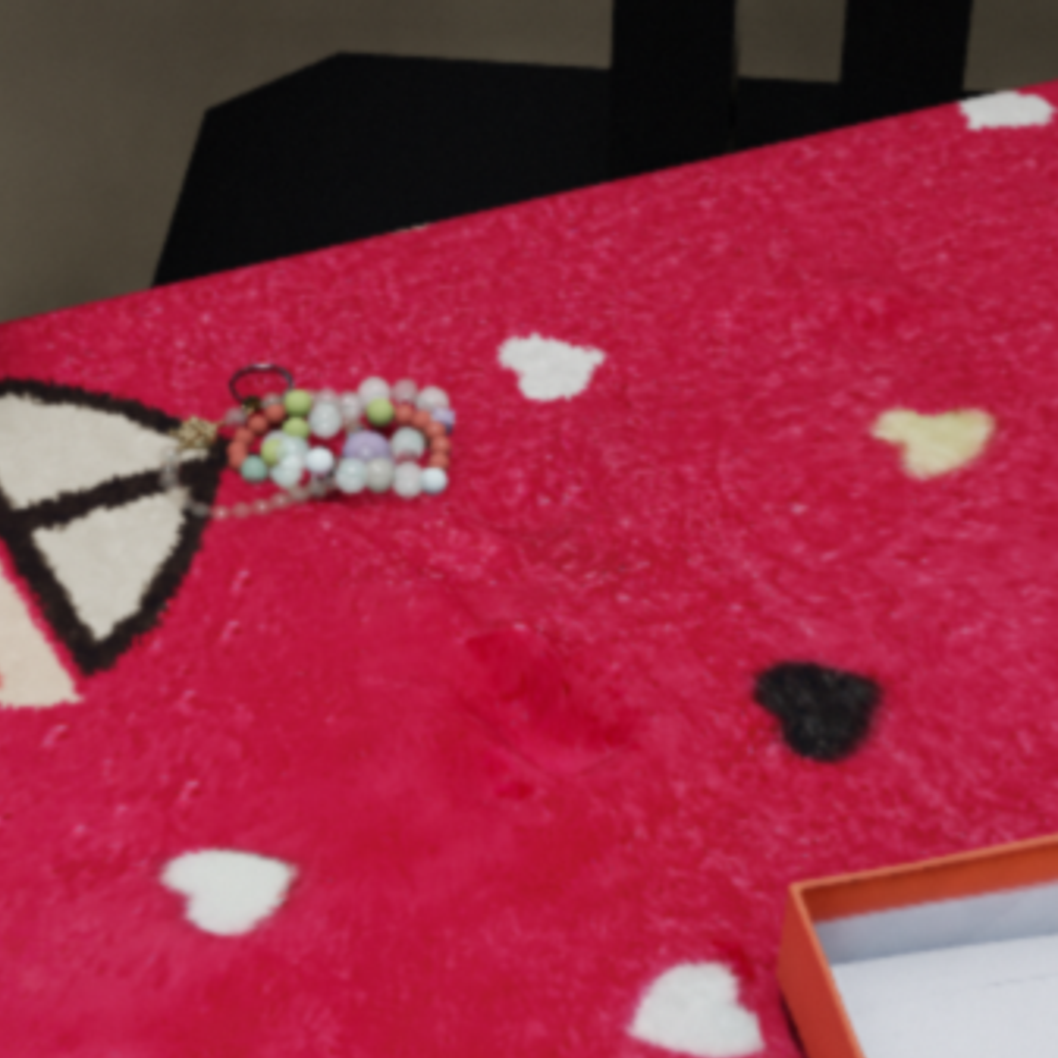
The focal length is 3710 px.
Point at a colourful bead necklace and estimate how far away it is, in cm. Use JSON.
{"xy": [372, 459], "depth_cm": 101.8}
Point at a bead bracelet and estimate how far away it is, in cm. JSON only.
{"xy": [205, 431], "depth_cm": 104.0}
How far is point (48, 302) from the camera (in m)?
2.231
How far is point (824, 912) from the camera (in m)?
0.865
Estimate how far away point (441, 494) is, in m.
1.024
